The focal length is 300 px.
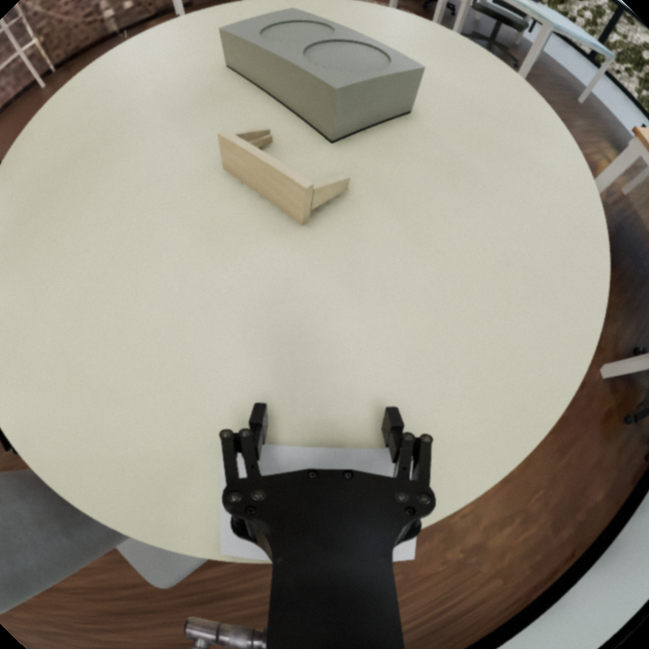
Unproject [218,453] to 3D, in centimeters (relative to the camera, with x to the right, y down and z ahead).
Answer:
(-7.3, 8.9, 18.8)

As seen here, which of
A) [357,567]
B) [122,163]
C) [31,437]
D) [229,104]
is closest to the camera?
[357,567]

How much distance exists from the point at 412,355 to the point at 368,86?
0.237 meters

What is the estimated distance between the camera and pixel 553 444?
90.8 cm

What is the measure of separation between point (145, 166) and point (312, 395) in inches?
11.18

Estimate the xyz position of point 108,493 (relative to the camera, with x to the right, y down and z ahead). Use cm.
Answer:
(-17.1, 13.5, 17.1)

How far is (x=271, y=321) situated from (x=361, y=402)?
3.33 inches

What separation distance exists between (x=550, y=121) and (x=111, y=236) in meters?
0.630

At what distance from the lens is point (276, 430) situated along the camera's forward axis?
0.194 m

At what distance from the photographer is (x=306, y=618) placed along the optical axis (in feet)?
0.208

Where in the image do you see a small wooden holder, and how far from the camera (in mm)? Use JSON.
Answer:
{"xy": [269, 181], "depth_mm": 215}

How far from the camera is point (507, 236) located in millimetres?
244

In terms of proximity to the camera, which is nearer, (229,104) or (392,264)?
(392,264)

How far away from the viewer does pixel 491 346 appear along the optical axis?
21.6 centimetres

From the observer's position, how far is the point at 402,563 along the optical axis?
79.1cm

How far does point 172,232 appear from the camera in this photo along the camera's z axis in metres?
0.230

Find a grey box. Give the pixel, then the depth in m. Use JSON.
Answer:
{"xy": [312, 68], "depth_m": 0.206}

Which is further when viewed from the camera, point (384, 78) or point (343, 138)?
point (343, 138)

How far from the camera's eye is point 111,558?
2.354 feet
